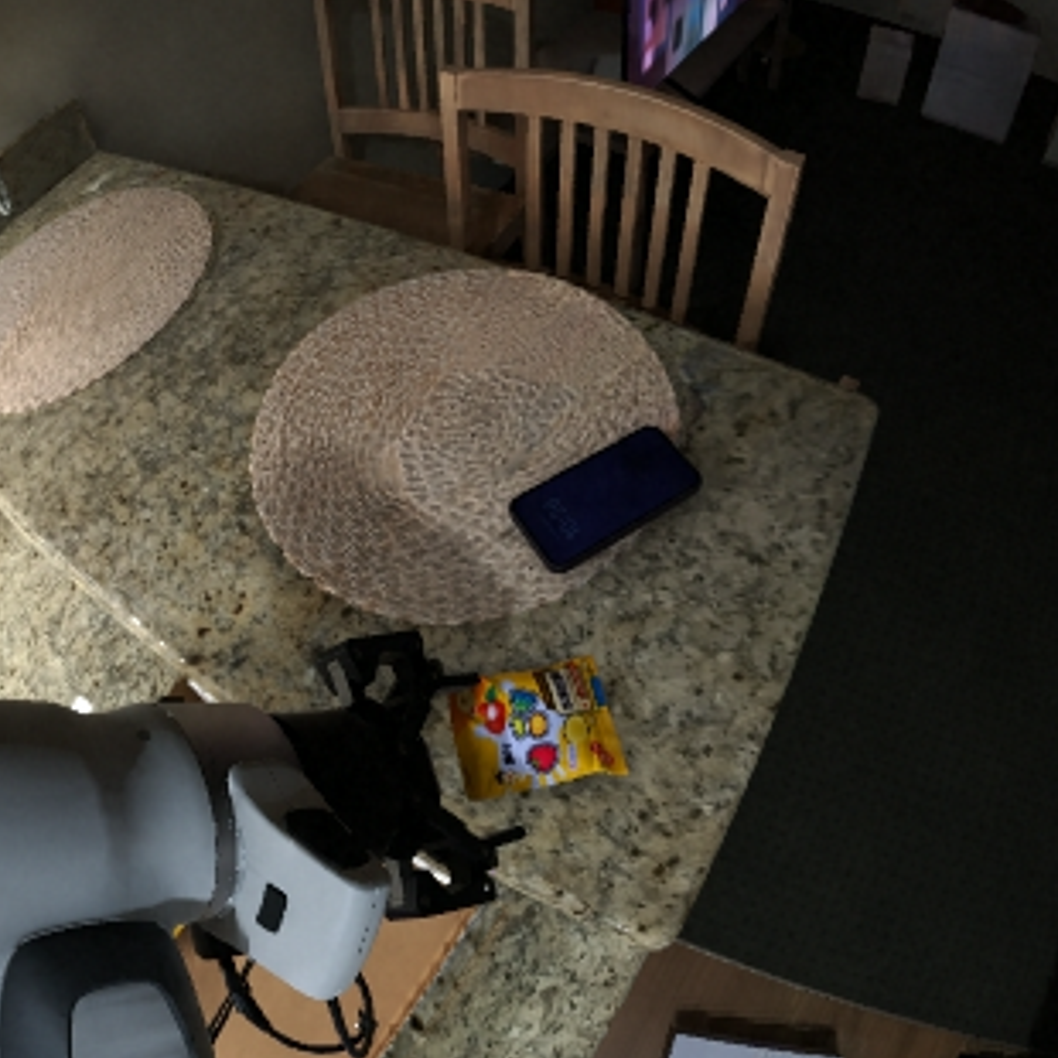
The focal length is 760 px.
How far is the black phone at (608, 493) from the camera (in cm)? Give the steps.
True size: about 14.4 cm
Edges: (529, 542), (682, 450)
Size in the image = sqrt((682 - 529)^2 + (542 - 450)^2) = 179 px
Distance = focal length * true size / size in the image = 760 * 14.4 / 179 = 61.1 cm
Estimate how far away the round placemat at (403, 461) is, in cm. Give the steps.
True size: about 37.1 cm
Edges: (256, 498), (675, 394)
Size in the image = sqrt((675 - 256)^2 + (498 - 394)^2) = 432 px
Distance = focal length * true size / size in the image = 760 * 37.1 / 432 = 65.3 cm
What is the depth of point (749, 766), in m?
0.474
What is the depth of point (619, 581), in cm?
55.6
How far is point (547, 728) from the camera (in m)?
0.471
